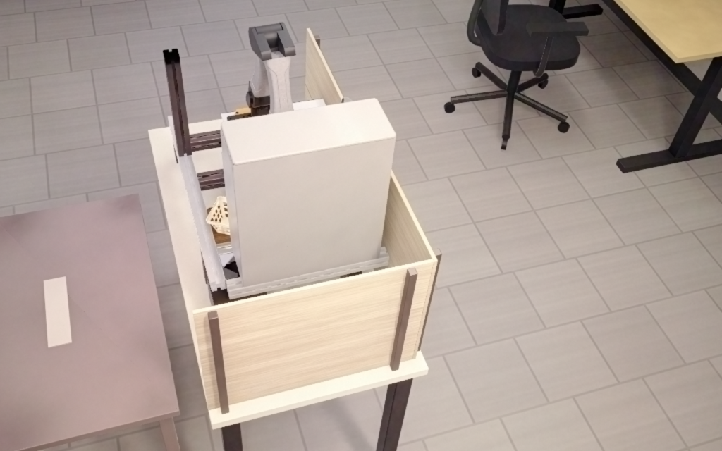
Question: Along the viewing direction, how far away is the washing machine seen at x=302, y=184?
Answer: 1.75 m

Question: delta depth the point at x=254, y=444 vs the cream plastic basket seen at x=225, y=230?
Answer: 0.50 m

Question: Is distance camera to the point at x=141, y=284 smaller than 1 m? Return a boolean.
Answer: false

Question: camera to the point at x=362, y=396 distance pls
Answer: 2.78 m

